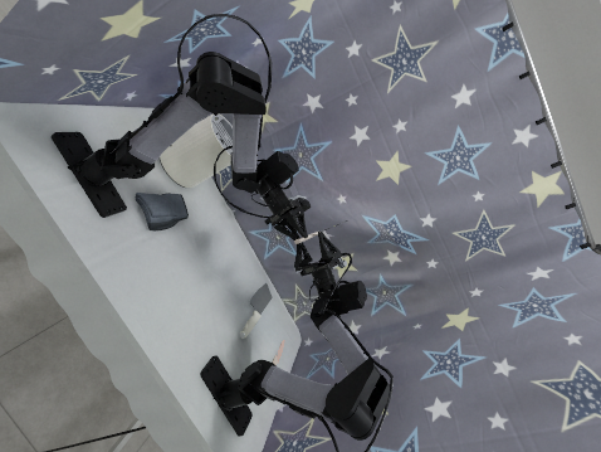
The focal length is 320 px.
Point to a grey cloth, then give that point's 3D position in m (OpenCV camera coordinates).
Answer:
(155, 210), at (-0.364, -0.038, 0.813)

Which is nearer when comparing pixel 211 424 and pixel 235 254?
pixel 211 424

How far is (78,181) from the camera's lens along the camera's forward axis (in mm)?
700

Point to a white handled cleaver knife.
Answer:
[260, 299]

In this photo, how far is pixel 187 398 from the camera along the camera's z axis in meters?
0.726

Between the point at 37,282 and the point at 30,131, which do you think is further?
the point at 37,282

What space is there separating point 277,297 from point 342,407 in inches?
26.80

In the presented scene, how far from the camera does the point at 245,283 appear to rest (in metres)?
1.095

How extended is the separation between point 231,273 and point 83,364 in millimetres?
748

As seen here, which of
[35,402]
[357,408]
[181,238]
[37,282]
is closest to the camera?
[357,408]

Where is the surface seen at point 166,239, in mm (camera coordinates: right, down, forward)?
(-354, 36, 857)

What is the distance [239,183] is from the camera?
781mm

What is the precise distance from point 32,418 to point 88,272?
0.814 m

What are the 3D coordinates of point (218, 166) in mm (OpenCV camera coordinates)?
(-244, -175, 953)

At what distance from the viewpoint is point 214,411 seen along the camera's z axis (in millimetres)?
775

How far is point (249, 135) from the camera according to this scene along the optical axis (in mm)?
678

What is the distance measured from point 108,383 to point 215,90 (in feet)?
4.281

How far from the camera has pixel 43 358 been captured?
1.154 metres

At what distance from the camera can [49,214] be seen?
2.040 feet
